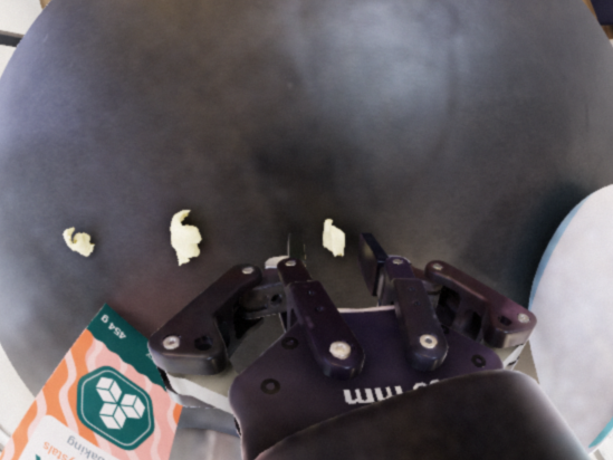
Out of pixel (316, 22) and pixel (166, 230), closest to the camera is pixel (316, 22).
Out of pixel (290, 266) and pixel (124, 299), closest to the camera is pixel (290, 266).
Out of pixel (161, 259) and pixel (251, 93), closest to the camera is pixel (251, 93).
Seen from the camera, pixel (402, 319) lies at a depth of 0.08 metres.
